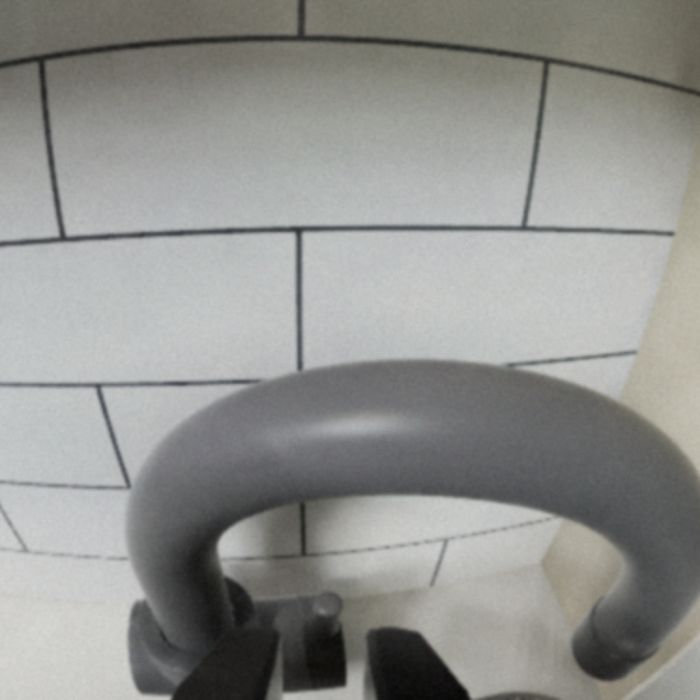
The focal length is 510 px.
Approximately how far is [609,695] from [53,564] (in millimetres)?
200

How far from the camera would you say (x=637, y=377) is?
134mm

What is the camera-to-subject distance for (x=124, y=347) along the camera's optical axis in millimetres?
107

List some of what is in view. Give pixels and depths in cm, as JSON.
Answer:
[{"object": "tap lever", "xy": [324, 669], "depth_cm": 12.6}, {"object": "tap spout", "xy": [575, 461], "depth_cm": 6.1}]

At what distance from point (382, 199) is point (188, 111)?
4.1cm

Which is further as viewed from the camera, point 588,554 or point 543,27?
point 588,554

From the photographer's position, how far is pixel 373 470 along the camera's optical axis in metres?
0.064

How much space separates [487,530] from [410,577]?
1.37 inches

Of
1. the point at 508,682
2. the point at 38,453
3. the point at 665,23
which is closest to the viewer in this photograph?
the point at 665,23

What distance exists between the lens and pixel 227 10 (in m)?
0.073

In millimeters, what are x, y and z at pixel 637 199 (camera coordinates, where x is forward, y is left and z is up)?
(106, -69, 35)

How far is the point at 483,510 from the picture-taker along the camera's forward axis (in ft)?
0.531

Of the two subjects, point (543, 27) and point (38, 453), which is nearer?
point (543, 27)

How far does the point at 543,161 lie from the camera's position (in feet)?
0.320

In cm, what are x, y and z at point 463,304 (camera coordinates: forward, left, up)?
(11.4, -2.6, 1.0)

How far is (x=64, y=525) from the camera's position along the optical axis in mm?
139

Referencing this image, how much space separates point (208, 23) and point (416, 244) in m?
0.060

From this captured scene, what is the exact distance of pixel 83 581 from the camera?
15.8 centimetres
